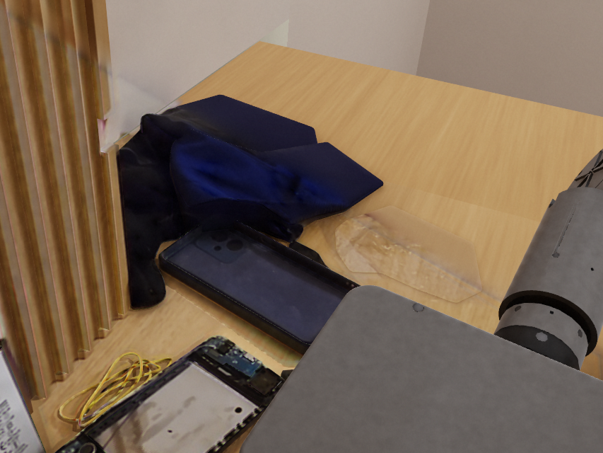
**Question:** Measure how far the dark phone case at (249, 287) and the clear plastic sheet at (428, 256) are from each other. (Unit: centimetres) A rough figure will do. Return JSON.
**Answer:** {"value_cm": 16}

**Question:** distance from the spot at (47, 265) to the coiled yellow cord at (97, 411) in centimetres? A rough figure will do. Return JSON.
**Answer:** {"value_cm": 10}

**Question:** camera to the spot at (456, 195) distance pls
(Unit: centimetres) A rough figure will do. Return JSON.
**Answer:** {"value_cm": 69}

**Question:** Guess how far the clear plastic sheet at (428, 256) is from the lens. (Unit: centimetres) A rough figure will do. Return JSON.
**Answer:** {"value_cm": 59}

**Question:** Give me the range from the camera to the dark phone case at (249, 287). (Unit: centimetres) A rough figure will do. Return JSON.
**Answer:** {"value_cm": 54}

**Question:** From this vantage point, how far off is the spot at (47, 265) in centimetres? A rough figure will do. Return JSON.
**Answer:** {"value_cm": 40}

**Question:** How far away does the coiled yellow cord at (97, 411) sit from the point where this was shot in centimetres? A rough figure will do. Return JSON.
**Answer:** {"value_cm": 43}

**Question:** How far is the spot at (594, 422) located from the spot at (226, 98) in centimetres? A rough figure will do. Return JSON.
**Answer:** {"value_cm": 55}

